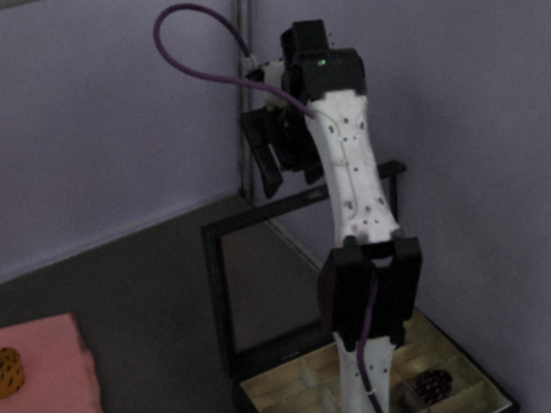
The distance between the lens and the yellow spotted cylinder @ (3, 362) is 1.30 m.
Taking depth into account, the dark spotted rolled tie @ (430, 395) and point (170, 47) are 0.74 m apart.
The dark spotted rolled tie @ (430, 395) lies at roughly 1.26 m from the camera.
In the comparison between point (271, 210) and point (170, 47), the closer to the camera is point (271, 210).
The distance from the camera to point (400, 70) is 1.24 m.
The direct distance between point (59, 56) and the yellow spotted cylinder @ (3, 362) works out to 0.49 m.
